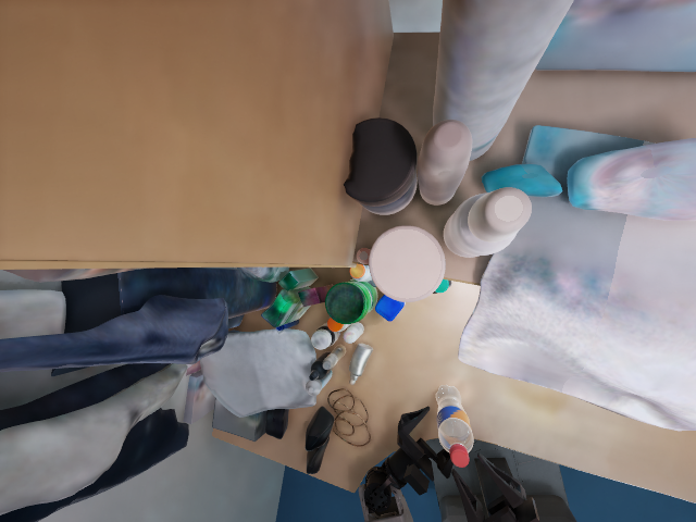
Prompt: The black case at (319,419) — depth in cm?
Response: 78.8 centimeters.

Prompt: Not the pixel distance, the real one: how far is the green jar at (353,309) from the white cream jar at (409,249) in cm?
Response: 39.9 centimeters.

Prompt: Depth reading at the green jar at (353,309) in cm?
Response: 63.5 centimeters.

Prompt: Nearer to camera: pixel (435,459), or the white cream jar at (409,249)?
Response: The white cream jar at (409,249).

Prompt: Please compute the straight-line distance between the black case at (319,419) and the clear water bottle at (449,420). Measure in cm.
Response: 37.7 centimeters.

